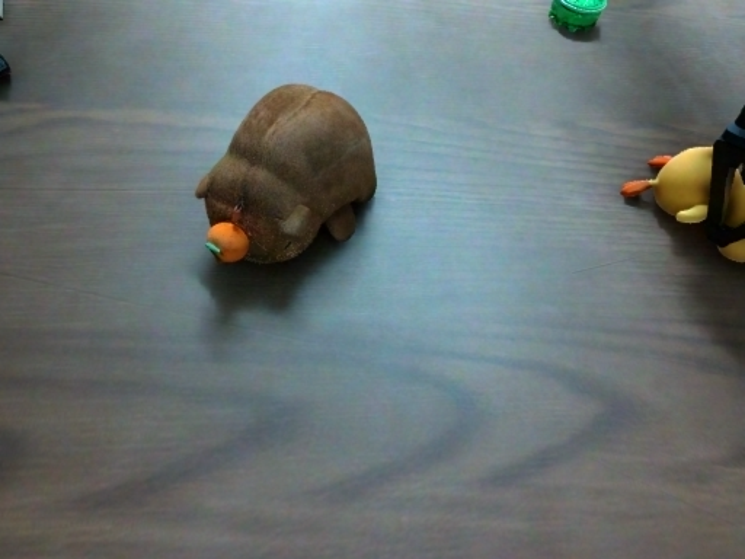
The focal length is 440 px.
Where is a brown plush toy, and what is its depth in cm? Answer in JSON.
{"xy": [277, 185], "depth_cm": 23.7}
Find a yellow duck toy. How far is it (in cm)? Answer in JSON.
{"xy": [688, 194], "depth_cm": 30.9}
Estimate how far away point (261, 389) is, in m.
0.244
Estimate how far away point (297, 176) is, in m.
0.240
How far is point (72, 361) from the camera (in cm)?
24.3
